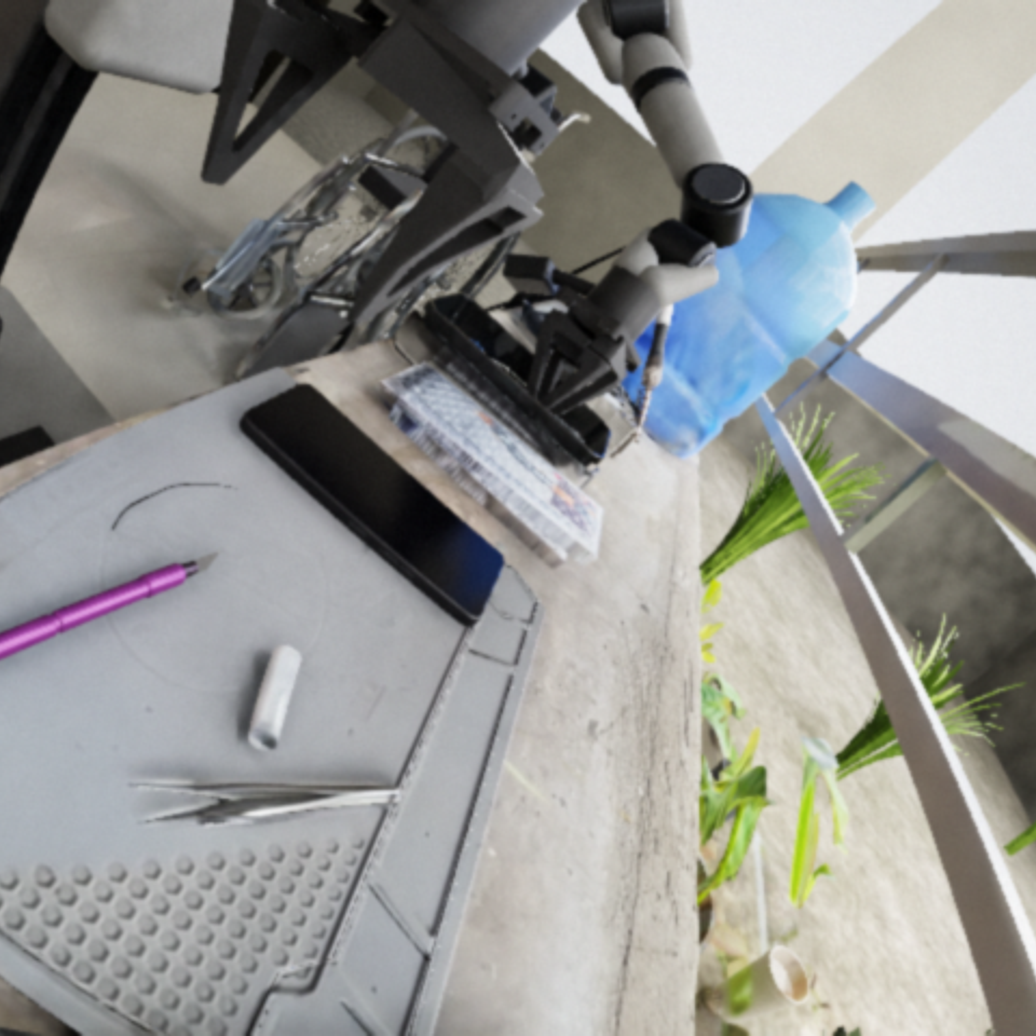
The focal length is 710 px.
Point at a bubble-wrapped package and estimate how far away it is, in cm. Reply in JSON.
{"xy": [538, 540], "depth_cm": 47.9}
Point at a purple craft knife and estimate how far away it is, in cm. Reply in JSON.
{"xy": [78, 611], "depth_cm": 18.1}
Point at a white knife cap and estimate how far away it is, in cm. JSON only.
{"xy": [268, 711], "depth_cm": 21.7}
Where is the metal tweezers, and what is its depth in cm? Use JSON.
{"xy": [264, 797], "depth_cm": 19.8}
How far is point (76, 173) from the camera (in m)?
1.268
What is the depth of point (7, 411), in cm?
58.1
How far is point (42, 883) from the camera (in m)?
0.124
